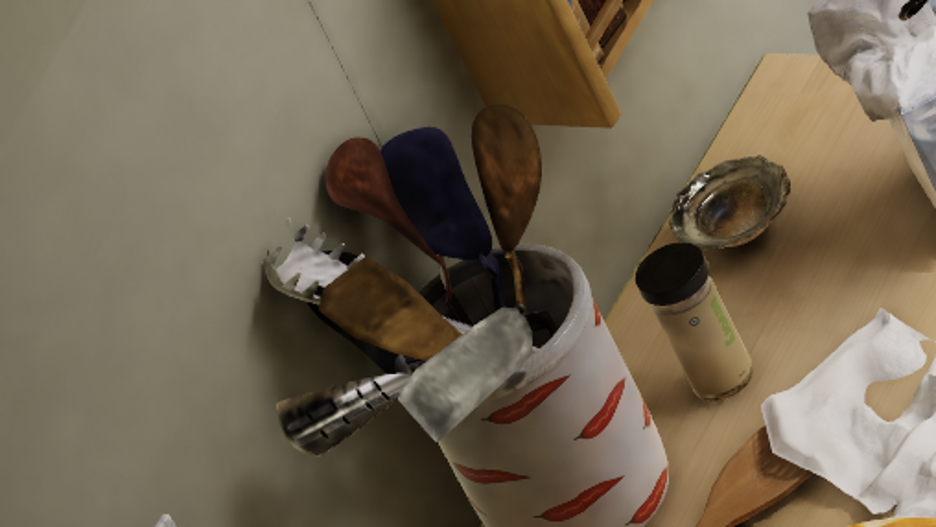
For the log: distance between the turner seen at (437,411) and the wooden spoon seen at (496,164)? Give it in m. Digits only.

0.24

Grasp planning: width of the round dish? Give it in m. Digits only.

0.09

